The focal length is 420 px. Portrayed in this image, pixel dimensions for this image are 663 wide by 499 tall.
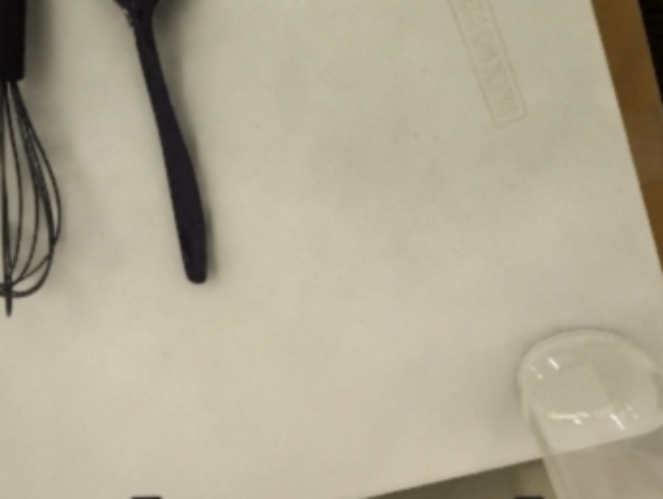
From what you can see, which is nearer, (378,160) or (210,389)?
(378,160)

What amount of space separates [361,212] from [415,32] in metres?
0.106

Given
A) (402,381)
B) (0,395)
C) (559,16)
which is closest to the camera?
(559,16)

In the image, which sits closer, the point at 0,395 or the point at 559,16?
the point at 559,16

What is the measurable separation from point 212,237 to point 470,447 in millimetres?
251

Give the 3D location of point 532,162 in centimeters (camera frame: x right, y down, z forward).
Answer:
(11.2, -5.2, 22.6)

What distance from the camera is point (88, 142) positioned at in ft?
0.807

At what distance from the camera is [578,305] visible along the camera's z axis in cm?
27.1

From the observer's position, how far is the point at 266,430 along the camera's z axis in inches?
14.16

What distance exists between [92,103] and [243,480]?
12.76 inches

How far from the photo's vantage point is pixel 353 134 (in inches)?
8.95

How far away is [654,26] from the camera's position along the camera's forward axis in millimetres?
257

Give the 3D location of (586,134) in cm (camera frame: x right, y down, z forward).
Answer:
(13.8, -6.4, 21.5)

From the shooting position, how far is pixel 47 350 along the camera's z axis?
0.339 m

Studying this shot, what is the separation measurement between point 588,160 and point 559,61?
0.191 feet

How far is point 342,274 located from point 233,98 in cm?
12.8

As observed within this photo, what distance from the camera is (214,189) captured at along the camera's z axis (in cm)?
25.4

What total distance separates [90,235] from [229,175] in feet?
0.356

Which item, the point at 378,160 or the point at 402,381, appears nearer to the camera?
the point at 378,160

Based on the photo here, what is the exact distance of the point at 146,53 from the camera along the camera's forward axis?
196 mm

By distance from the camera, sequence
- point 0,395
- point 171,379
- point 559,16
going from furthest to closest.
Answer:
point 0,395 > point 171,379 > point 559,16

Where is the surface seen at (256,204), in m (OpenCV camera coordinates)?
(-0.045, -0.031, 0.257)

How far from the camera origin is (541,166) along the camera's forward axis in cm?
22.6
